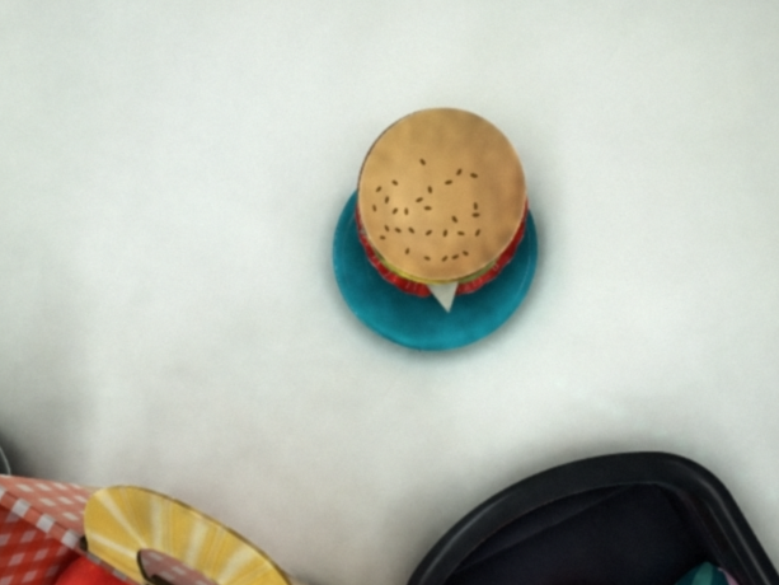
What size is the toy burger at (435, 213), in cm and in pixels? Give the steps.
Actual size ~ 8.2 cm
Edge pixels: (398, 288), (483, 118)
Size in pixels = sqrt((483 - 398)**2 + (288 - 118)**2) = 190 px
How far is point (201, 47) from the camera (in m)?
0.274
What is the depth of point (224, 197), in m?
0.270
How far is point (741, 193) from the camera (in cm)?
23.9
